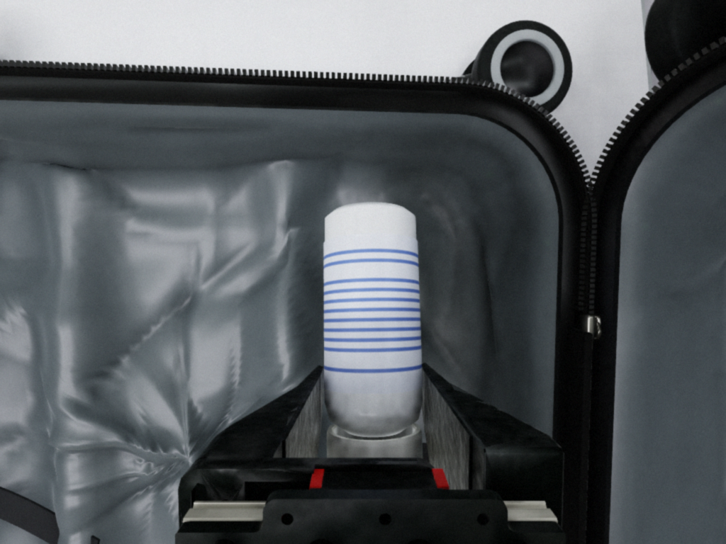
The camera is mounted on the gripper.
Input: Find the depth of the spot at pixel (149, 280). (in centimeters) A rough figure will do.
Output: Close to 25 centimeters.
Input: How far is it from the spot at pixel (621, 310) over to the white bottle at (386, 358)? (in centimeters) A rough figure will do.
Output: I get 10 centimeters.
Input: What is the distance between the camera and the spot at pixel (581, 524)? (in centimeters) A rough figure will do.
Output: That's 17 centimeters.
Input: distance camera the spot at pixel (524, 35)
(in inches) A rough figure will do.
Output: About 8 inches from the camera.
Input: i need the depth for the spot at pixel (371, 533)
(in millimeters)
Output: Roughly 81 millimeters from the viewpoint.
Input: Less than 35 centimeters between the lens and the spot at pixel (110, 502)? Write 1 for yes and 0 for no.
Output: 1
